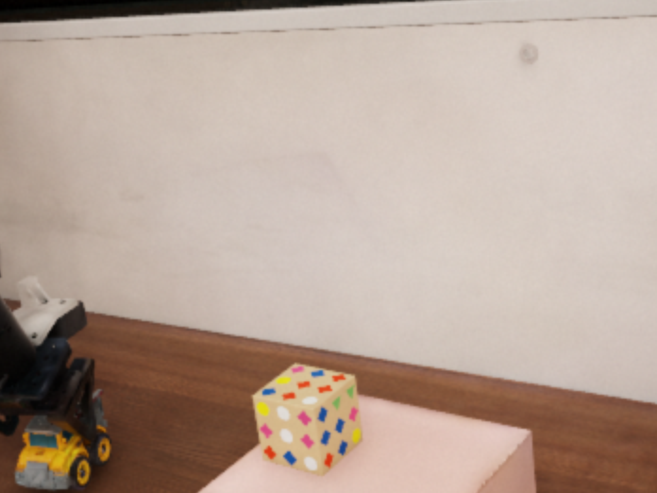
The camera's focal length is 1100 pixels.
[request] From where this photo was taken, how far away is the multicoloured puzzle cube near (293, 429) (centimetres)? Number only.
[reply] 79
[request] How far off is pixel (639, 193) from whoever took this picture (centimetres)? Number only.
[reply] 98
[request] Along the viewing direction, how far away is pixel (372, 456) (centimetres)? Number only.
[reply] 81
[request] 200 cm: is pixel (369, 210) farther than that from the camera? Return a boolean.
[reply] False
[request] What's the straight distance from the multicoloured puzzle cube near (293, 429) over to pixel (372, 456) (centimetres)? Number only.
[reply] 6
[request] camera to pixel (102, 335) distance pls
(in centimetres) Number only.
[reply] 135
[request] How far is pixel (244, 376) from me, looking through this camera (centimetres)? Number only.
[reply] 120
